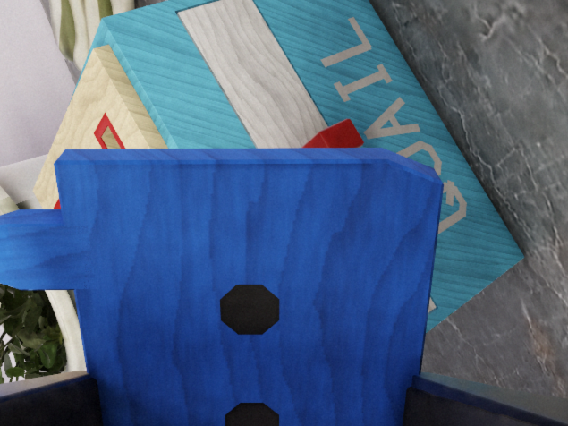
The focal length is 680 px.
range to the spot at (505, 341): 34.5cm
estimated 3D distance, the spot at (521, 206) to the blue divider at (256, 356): 24.0cm
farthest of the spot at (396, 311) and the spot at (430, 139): the spot at (430, 139)
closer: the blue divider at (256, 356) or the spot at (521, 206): the blue divider at (256, 356)
